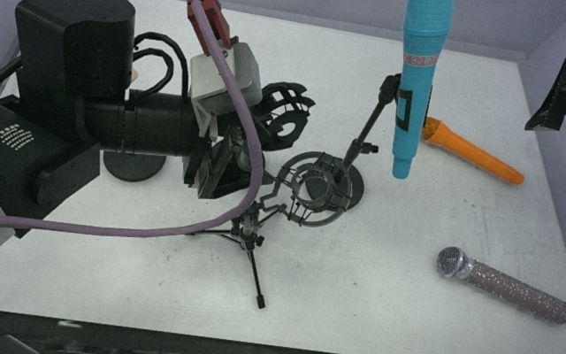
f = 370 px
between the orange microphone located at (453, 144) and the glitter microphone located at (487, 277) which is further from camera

The orange microphone.

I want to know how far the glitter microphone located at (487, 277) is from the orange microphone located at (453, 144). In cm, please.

26.7cm.

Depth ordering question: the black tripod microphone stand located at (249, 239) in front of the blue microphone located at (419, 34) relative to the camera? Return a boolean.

False

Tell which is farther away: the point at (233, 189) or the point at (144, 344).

The point at (144, 344).

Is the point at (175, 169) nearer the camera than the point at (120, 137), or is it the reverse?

The point at (120, 137).

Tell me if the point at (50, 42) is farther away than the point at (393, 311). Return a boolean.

False

